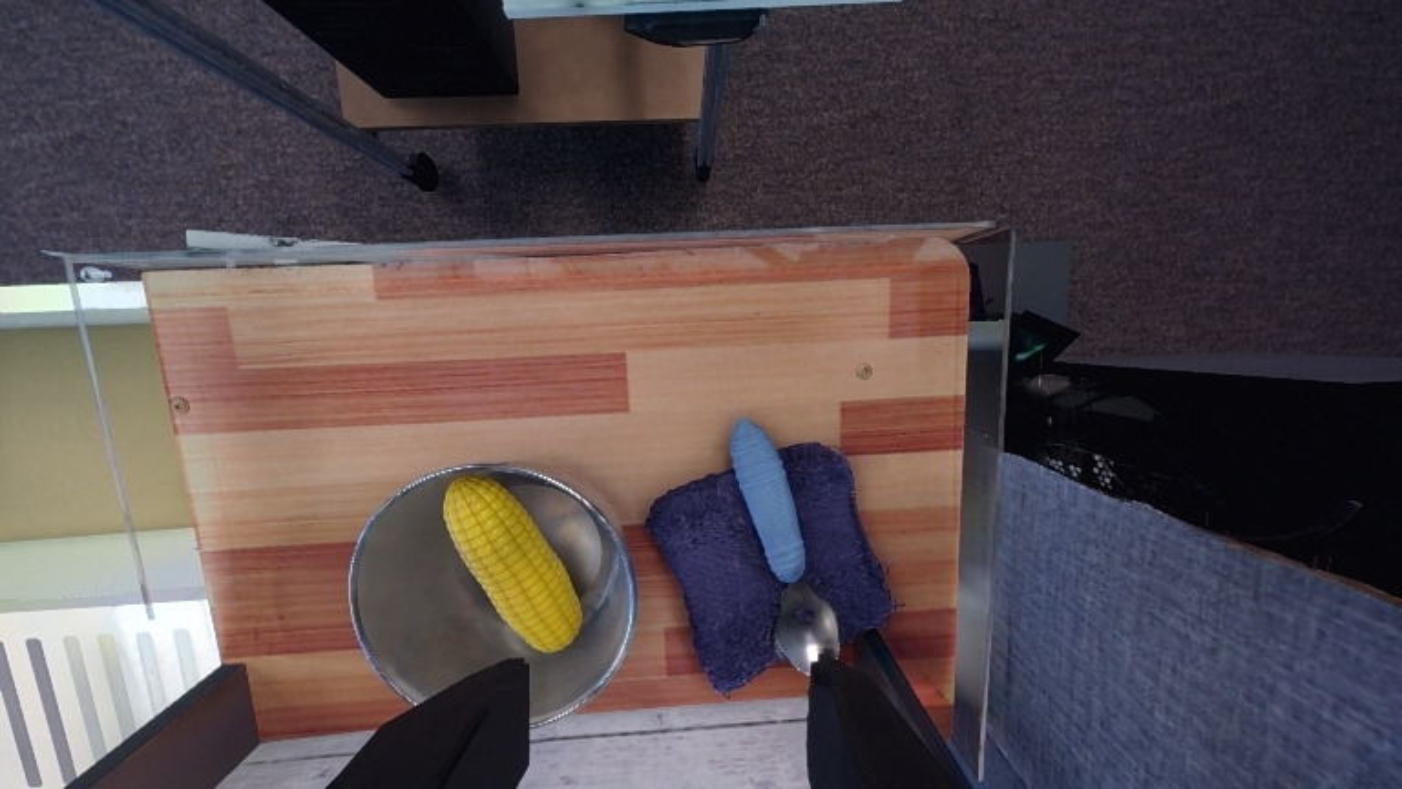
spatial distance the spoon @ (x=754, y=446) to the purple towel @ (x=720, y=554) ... 6 cm.
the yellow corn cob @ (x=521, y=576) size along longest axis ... 9 cm.
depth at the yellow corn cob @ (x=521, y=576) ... 19 cm.
